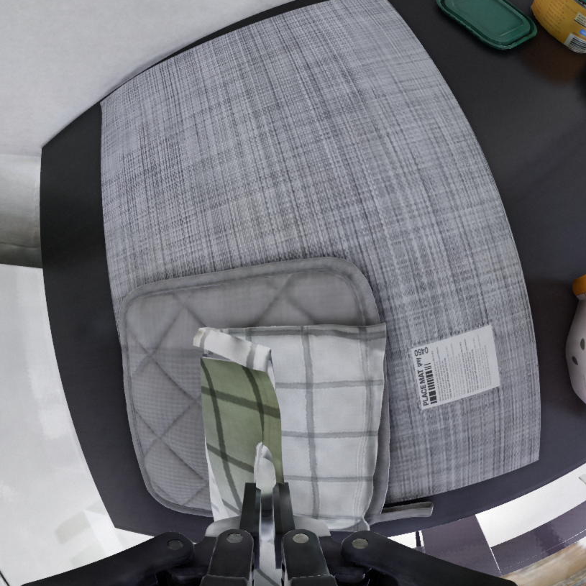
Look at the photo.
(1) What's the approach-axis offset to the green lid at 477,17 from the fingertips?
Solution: roughly 0.020 m
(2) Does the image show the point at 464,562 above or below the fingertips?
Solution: below
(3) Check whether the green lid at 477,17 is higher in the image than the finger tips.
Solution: yes
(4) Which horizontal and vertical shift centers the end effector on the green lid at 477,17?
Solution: 0.199 m to the right, 0.349 m up
